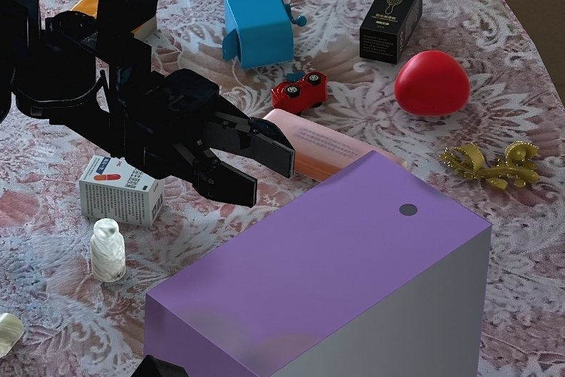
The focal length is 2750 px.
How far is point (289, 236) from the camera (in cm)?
202.7
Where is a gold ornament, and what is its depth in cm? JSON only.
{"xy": [506, 169], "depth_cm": 252.5}
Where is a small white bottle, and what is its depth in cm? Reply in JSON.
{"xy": [108, 261], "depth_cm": 241.3}
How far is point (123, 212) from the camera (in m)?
2.488
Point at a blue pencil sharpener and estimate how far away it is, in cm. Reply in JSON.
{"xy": [255, 35], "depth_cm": 263.2}
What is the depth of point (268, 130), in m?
2.270
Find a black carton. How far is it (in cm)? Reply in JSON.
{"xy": [394, 36], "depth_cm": 263.7}
